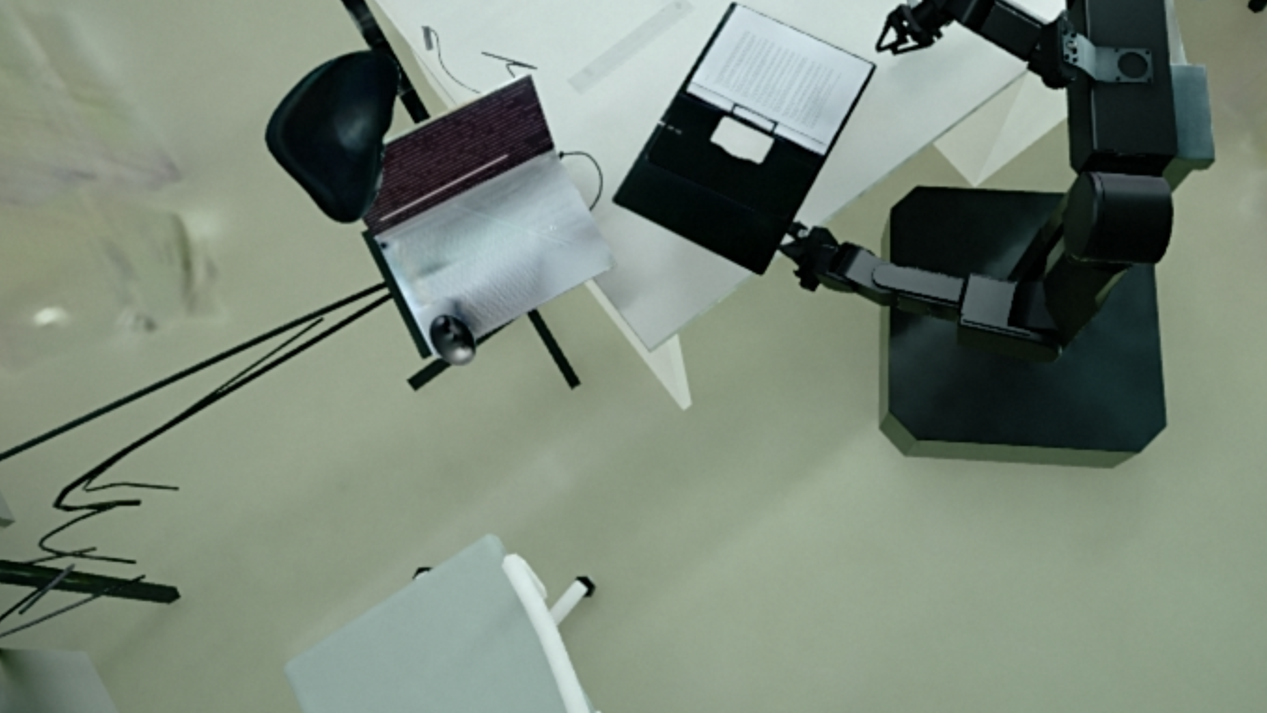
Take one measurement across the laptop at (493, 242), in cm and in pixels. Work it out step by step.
Actual size ≈ 37.6 cm
Edges: (431, 117), (528, 311)
Size in the image = √((528 - 431)² + (311 - 117)²) = 217 px
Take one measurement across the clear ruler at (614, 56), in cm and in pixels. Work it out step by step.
Actual size ≈ 29.6 cm
Edges: (574, 87), (688, 1)
Size in the image = √((688 - 574)² + (87 - 1)²) = 143 px
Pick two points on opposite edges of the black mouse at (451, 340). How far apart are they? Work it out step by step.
Actual size ≈ 9.4 cm
Edges: (432, 321), (471, 359)
Size in the image = √((471 - 432)² + (359 - 321)²) = 54 px
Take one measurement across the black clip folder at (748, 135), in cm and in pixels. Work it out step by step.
Actual size ≈ 32.7 cm
Edges: (674, 95), (818, 174)
Size in the image = √((818 - 674)² + (174 - 95)²) = 164 px
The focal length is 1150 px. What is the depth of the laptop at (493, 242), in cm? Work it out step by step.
Distance from the camera = focal length · actual size / size in the image = 1150 · 37.6 / 217 = 199.3 cm
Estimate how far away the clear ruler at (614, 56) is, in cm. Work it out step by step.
Distance from the camera = focal length · actual size / size in the image = 1150 · 29.6 / 143 = 238.0 cm
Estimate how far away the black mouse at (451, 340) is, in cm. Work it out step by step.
Distance from the camera = focal length · actual size / size in the image = 1150 · 9.4 / 54 = 200.2 cm
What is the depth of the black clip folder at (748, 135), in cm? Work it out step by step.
Distance from the camera = focal length · actual size / size in the image = 1150 · 32.7 / 164 = 229.3 cm
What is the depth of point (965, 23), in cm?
206.3
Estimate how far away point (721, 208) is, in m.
2.170
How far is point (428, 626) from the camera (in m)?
2.173
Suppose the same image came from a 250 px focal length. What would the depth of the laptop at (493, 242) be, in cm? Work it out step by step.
Distance from the camera = focal length · actual size / size in the image = 250 · 37.6 / 217 = 43.3 cm
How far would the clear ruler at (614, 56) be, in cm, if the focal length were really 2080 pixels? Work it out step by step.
Distance from the camera = focal length · actual size / size in the image = 2080 · 29.6 / 143 = 430.5 cm
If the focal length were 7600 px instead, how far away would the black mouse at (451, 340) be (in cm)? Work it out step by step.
Distance from the camera = focal length · actual size / size in the image = 7600 · 9.4 / 54 = 1323.0 cm
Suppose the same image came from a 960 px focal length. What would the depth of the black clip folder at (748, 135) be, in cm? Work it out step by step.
Distance from the camera = focal length · actual size / size in the image = 960 · 32.7 / 164 = 191.4 cm
